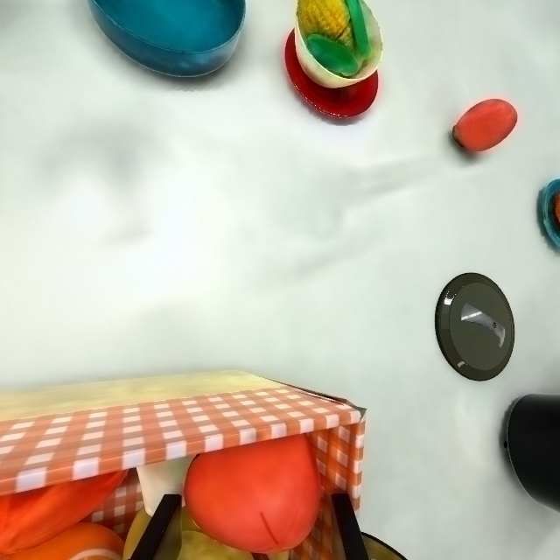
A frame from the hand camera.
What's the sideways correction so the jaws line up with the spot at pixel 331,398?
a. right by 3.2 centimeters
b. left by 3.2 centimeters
a
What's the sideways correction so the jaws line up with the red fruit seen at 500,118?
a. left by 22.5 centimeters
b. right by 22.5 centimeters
b
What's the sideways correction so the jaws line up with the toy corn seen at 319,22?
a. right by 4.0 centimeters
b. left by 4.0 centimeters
a
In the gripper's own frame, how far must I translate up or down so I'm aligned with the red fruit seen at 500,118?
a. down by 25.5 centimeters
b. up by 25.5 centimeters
b
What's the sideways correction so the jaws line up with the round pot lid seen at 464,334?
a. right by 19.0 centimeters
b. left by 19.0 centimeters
a
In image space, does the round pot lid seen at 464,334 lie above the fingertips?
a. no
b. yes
b
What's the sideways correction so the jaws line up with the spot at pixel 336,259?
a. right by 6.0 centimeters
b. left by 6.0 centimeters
a
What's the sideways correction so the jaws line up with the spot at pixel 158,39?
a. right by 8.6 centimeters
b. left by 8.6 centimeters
b
